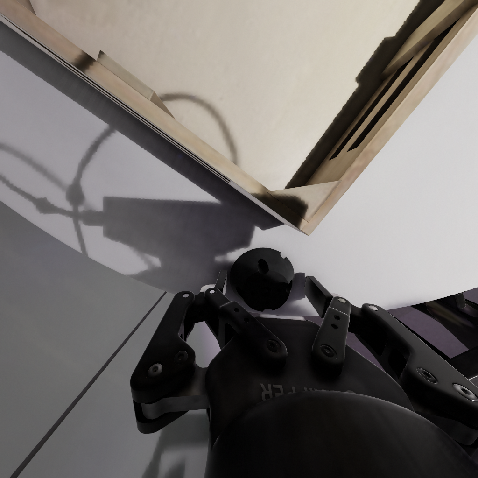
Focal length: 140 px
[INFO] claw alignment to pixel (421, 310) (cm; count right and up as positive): (+37.4, -15.0)
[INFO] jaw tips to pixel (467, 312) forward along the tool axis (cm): 4.6
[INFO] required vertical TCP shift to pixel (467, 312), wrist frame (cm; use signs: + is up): -8.7
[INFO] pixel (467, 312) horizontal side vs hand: right
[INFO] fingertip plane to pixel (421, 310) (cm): 12.5
